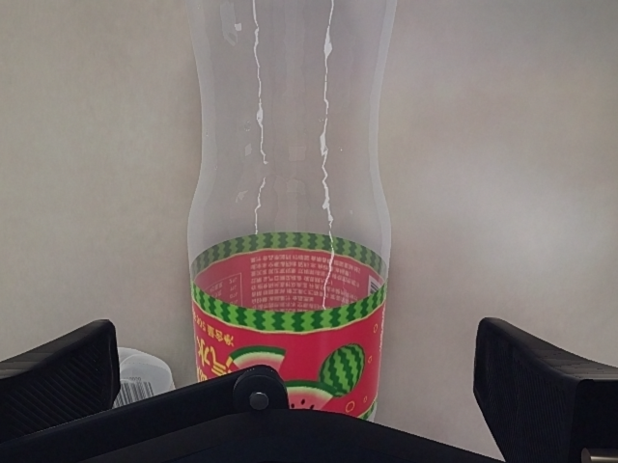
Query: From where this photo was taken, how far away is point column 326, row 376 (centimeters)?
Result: It's 19.4 centimeters away.
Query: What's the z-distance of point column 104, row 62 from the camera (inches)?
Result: About 9.2 inches from the camera.
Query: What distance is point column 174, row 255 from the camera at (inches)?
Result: Estimated at 10.0 inches.
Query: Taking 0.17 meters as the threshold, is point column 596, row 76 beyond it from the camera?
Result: Yes
